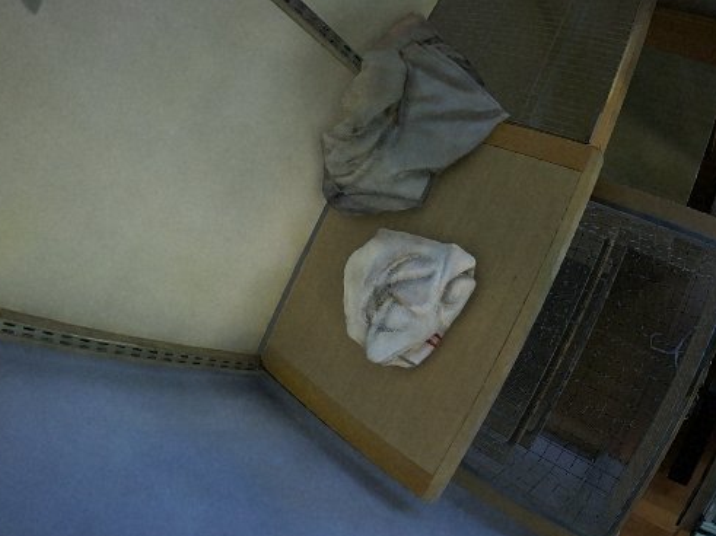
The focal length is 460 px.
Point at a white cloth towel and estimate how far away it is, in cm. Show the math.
Pixel: (410, 286)
Endpoints: (362, 347), (435, 240)
Size in pixels = √((435 − 362)² + (347 − 240)²) = 130 px
Real size ≈ 19.4 cm
Distance from the camera = focal length × real size ÷ size in pixels = 460 × 19.4 ÷ 130 = 68.6 cm
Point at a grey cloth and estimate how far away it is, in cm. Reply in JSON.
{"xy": [406, 82], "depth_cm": 73.1}
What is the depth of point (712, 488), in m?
0.564
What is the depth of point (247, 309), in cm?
83.0
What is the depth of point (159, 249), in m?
0.642
